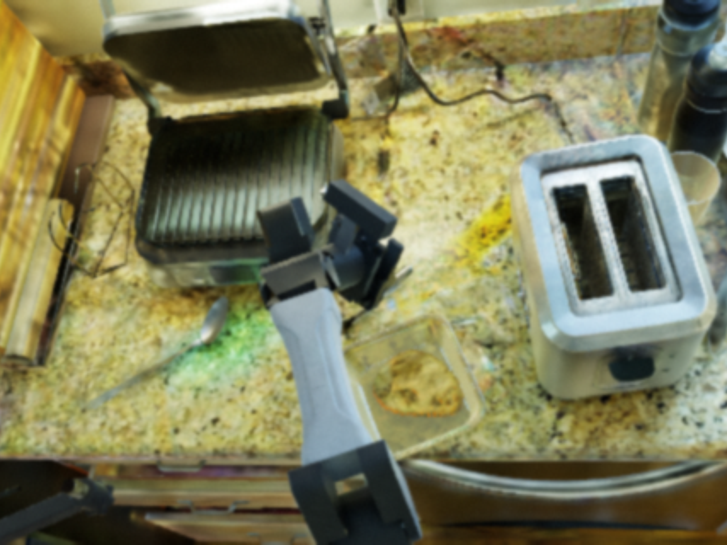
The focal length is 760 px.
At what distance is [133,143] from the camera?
1.303 metres

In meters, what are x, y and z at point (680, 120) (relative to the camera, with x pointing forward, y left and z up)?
(0.986, -0.413, 0.199)

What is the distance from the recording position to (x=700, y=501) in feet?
4.431

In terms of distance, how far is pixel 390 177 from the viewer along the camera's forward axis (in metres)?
1.170

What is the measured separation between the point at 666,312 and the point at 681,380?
202 mm

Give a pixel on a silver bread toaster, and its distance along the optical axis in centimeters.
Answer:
(644, 222), 87.9 centimeters

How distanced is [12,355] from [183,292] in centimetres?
25.1

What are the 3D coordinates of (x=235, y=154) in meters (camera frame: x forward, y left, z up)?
(1.133, 0.191, 0.177)

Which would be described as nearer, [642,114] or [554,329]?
[554,329]

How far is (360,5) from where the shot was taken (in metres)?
1.160

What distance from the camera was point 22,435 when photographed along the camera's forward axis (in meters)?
1.085

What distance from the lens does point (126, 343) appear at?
3.684 ft

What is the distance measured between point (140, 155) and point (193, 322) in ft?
1.132

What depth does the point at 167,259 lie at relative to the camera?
3.550 ft

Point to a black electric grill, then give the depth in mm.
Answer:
(164, 63), 1084 mm

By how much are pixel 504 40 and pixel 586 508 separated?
921 mm

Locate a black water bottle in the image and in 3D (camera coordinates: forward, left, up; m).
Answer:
(705, 131), at (0.970, -0.439, 0.180)

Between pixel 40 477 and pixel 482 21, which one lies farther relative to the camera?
pixel 40 477

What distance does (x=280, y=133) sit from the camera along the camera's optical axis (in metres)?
1.135

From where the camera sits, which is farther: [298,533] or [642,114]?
[298,533]
